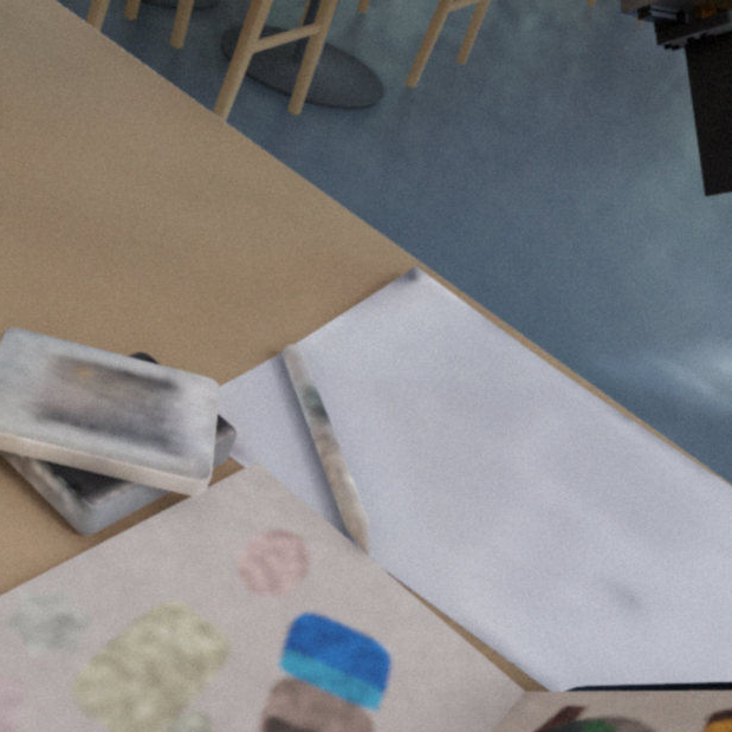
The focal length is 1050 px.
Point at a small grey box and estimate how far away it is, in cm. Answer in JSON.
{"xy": [96, 498], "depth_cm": 39.2}
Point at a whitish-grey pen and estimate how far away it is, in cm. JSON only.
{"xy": [309, 392], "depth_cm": 49.3}
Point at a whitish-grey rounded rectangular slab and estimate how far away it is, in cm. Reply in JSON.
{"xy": [66, 425], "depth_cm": 40.3}
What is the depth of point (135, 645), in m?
0.36
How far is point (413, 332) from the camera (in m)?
0.58
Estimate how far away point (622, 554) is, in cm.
48.8
